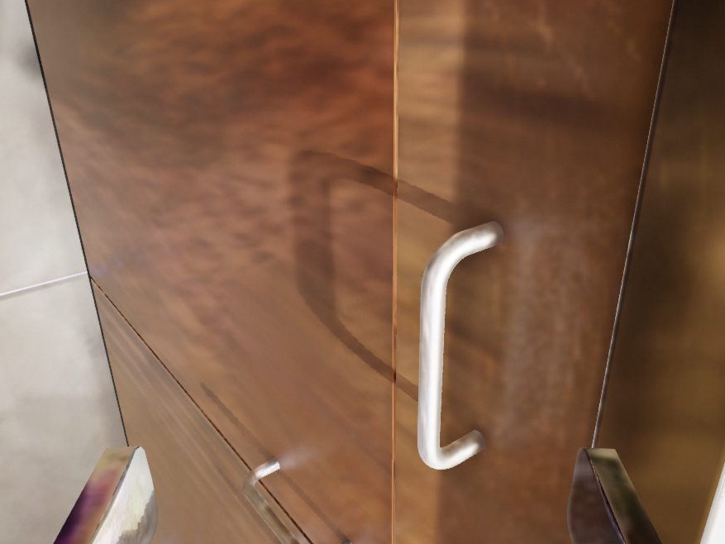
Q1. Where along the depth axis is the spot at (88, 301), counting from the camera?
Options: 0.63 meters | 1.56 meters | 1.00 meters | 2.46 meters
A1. 1.00 meters

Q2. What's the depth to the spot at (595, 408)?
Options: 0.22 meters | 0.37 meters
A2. 0.22 meters

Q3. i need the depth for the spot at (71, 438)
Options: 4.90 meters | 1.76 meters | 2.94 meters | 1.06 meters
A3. 1.06 meters

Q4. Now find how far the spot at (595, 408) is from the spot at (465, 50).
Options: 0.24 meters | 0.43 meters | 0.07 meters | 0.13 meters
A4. 0.13 meters

